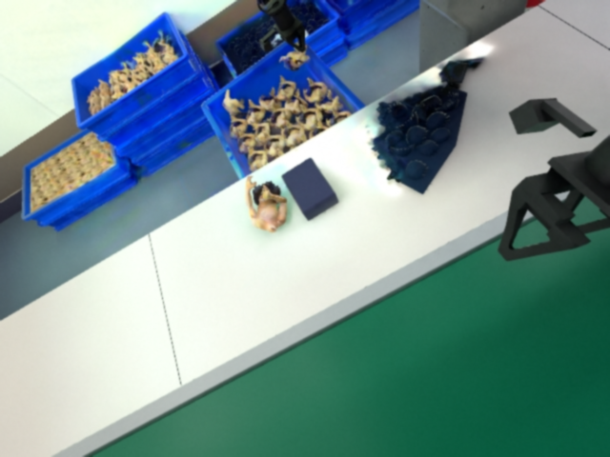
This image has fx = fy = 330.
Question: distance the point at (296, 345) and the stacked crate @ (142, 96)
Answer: roughly 63 inches

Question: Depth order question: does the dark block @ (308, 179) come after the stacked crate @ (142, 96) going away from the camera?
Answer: no

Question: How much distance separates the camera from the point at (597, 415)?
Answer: roughly 17 inches

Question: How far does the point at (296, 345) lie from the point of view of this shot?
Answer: roughly 23 inches

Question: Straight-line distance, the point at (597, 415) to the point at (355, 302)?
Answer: roughly 13 inches

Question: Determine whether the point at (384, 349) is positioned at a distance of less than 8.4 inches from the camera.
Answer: no

